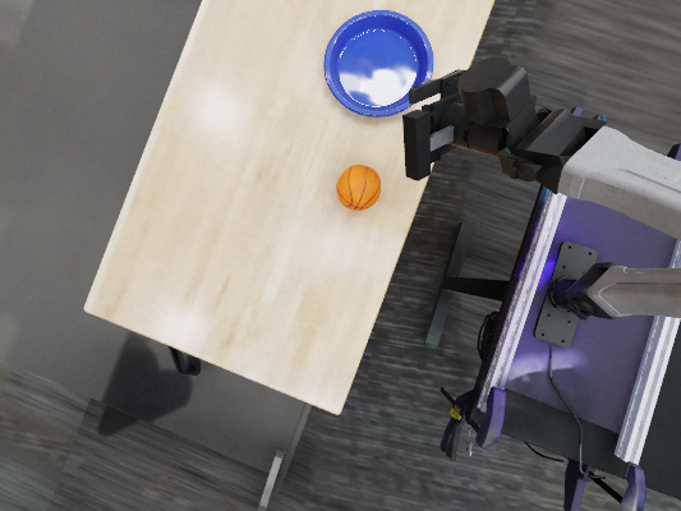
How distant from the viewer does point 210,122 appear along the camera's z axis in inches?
28.69

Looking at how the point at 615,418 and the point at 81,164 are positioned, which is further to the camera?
the point at 81,164

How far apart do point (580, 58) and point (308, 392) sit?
80.51 inches

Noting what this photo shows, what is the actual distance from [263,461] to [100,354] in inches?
39.03

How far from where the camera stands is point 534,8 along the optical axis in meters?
1.77

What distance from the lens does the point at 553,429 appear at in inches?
28.25

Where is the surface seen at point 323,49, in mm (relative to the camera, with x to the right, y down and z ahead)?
(-37, -439, 734)

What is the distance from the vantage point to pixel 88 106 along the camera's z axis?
5.777 feet

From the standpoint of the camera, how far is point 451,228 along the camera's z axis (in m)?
1.72

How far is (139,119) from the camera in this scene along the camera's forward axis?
1.76m

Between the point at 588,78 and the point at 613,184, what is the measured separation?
1.85 metres

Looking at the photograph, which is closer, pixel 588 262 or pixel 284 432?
pixel 588 262

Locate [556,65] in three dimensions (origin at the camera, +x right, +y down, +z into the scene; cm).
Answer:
(105.3, -93.0, 175.6)

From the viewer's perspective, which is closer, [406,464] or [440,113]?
[440,113]

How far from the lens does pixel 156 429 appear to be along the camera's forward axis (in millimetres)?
1682

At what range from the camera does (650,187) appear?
13.48 inches

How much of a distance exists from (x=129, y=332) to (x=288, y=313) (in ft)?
4.64

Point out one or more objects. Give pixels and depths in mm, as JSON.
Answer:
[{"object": "blue plate", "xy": [374, 74], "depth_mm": 729}, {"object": "orange ball", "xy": [366, 183], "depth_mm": 638}]
